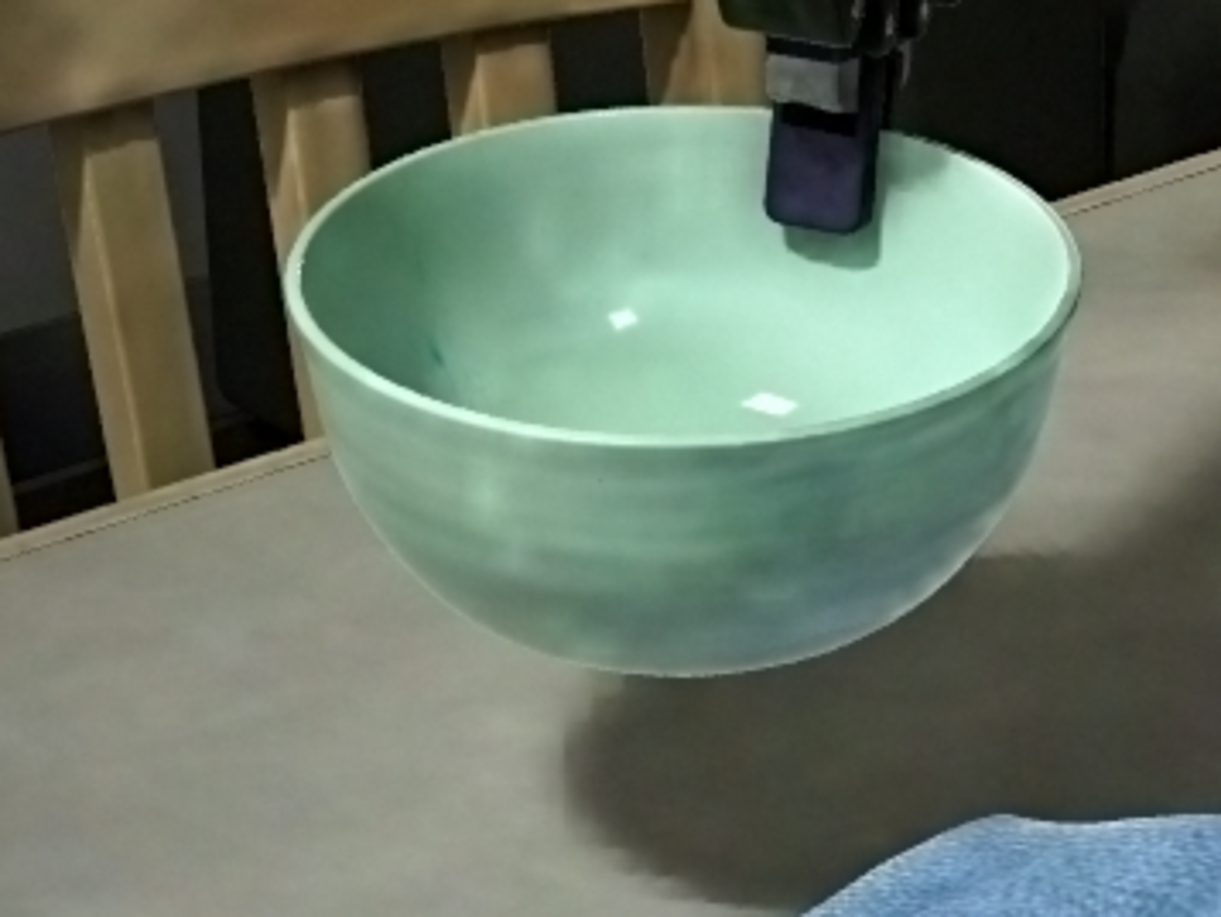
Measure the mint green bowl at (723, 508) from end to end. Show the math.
True size: about 13.5 cm
Edges: (314, 391), (1052, 391)
Size in pixels = 1052 - 314 = 738 px
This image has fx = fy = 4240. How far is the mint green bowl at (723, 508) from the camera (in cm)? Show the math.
Distance from the camera = focal length * true size / size in pixels = 4240 * 13.5 / 738 = 77.6 cm
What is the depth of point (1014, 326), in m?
0.836
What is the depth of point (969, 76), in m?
2.261
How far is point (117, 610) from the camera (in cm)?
95.0
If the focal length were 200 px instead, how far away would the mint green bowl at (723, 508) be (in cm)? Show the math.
Distance from the camera = focal length * true size / size in pixels = 200 * 13.5 / 738 = 3.7 cm
